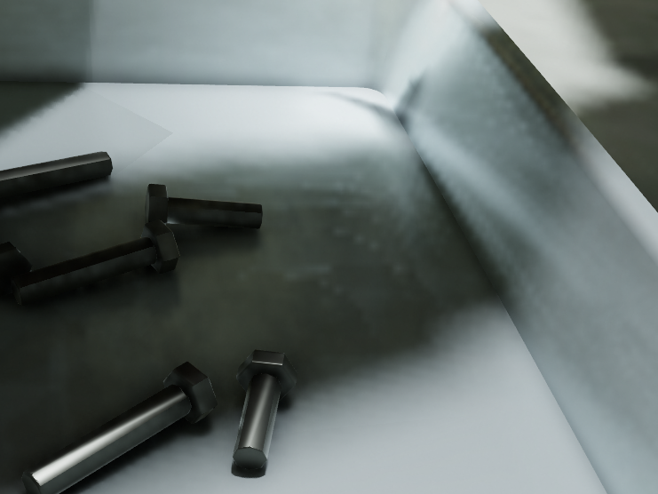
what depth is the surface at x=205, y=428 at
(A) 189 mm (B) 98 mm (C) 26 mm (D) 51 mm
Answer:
(A)
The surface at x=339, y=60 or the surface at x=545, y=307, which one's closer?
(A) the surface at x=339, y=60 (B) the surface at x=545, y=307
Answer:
(B)
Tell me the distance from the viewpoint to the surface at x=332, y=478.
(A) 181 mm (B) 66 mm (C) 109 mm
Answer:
(A)
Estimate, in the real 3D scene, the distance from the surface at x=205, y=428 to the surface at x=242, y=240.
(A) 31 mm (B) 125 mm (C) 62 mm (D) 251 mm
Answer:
(C)
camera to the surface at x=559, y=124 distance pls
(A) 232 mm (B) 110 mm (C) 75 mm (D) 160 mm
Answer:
(A)
